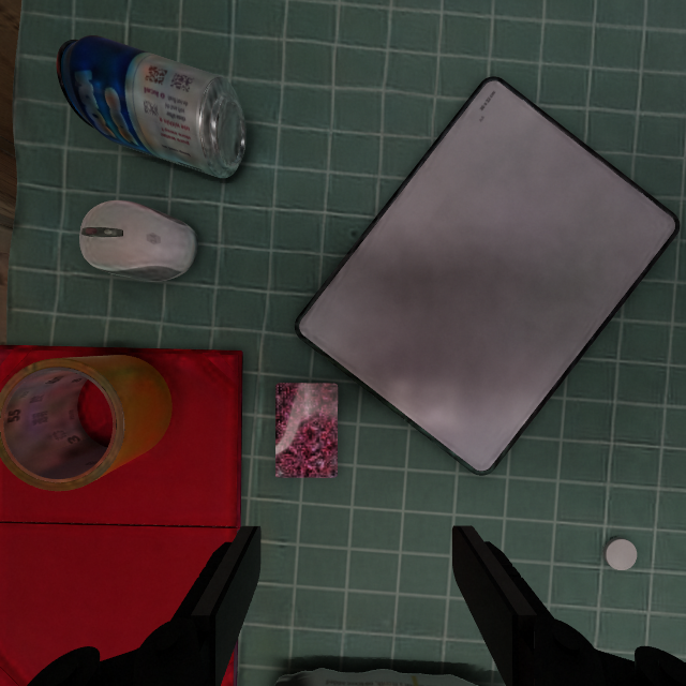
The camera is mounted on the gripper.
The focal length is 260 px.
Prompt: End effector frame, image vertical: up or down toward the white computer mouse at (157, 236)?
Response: up

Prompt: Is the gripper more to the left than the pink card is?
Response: No

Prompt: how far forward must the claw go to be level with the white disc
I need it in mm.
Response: 133

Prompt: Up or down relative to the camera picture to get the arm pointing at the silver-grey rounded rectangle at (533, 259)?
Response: up

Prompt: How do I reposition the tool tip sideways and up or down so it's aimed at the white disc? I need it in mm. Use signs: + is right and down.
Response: 252, 109

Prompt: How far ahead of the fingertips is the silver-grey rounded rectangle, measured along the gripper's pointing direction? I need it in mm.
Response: 128

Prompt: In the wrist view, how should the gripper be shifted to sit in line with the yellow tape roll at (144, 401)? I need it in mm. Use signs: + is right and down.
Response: -162, -38

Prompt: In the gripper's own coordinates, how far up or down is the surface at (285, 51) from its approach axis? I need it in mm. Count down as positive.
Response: -355

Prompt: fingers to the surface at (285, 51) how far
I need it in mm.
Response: 382

